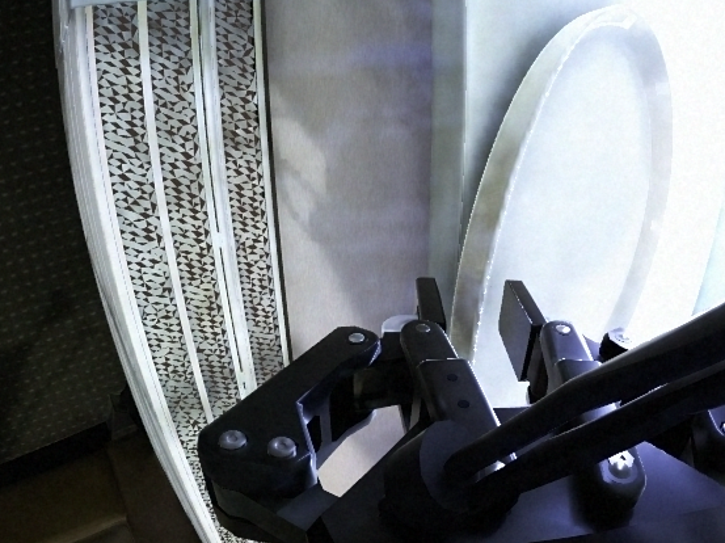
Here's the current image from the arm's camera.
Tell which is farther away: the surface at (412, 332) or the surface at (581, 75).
That would be the surface at (581, 75).
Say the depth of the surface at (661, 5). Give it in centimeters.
It's roughly 25.2 centimetres from the lens.
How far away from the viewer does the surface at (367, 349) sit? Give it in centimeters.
That's 11.2 centimetres.
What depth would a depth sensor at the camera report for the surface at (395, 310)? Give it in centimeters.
Around 23.3 centimetres.
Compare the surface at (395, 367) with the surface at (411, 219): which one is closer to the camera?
That's the surface at (395, 367).
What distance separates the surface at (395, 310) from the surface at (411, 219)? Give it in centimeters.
roughly 5.3 centimetres
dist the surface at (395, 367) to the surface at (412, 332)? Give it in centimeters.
Estimated: 1.0 centimetres.
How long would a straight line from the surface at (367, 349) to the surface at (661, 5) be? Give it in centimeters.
About 34.9 centimetres apart.
